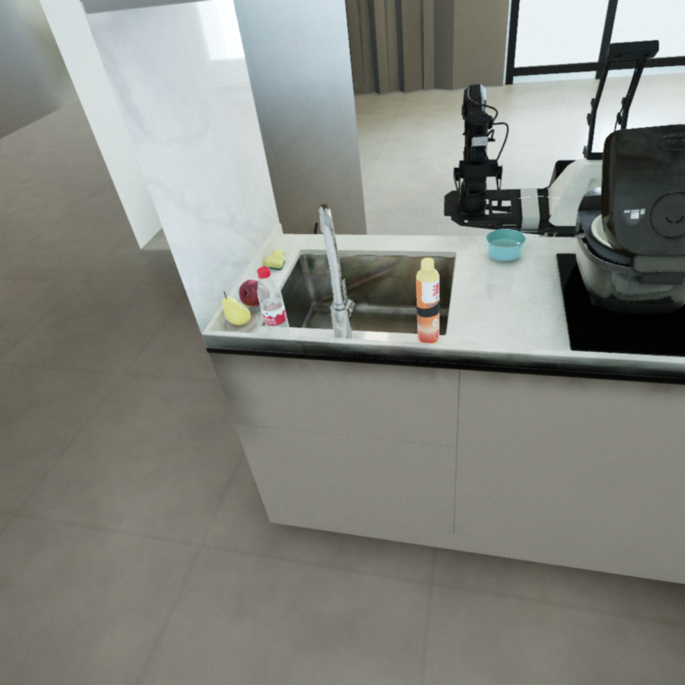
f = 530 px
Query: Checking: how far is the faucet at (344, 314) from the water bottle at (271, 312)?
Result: About 19cm
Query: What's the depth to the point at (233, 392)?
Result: About 146cm
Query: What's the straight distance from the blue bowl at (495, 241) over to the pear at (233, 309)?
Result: About 79cm
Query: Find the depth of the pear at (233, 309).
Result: About 137cm
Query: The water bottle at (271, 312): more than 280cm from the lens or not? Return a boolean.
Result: False
